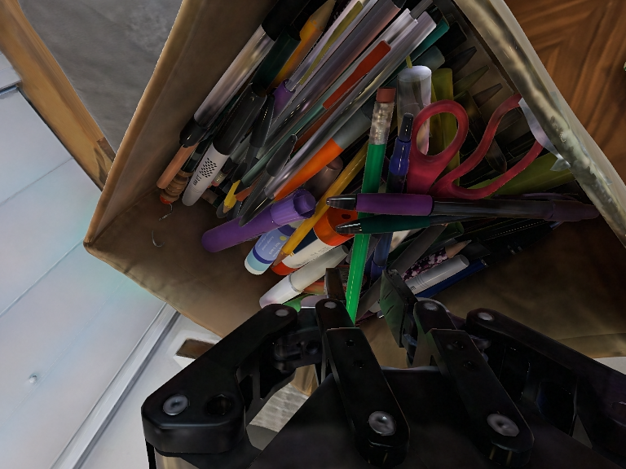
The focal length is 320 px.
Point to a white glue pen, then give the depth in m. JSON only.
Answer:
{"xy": [278, 291], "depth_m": 0.256}

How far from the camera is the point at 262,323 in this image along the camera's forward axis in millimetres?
109

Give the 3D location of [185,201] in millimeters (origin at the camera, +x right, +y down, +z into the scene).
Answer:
(-100, -26, 251)

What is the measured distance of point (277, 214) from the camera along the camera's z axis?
19.1cm

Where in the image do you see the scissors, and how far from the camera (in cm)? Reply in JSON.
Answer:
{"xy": [420, 179], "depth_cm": 16.4}

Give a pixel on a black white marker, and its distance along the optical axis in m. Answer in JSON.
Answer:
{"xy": [239, 130], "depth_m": 0.172}

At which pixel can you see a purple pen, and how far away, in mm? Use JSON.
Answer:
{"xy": [396, 202], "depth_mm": 160}

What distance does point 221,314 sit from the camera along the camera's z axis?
24.6 cm

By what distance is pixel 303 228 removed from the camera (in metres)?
0.200

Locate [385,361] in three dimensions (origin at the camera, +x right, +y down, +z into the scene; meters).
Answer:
(0.050, 0.087, 0.220)

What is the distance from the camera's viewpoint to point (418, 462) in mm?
65

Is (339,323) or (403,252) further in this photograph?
(403,252)

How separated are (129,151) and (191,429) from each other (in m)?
0.116

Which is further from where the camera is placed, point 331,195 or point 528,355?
point 331,195

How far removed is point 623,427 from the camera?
7.4 cm

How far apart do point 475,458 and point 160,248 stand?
8.87 inches

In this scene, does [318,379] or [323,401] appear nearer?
[323,401]

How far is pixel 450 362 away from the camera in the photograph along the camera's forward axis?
8.6cm

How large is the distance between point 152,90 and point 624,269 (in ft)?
0.690

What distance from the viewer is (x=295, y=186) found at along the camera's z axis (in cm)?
18.9

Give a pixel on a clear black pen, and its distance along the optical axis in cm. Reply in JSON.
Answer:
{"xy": [233, 77], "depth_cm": 15.7}

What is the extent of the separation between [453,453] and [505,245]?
154 millimetres
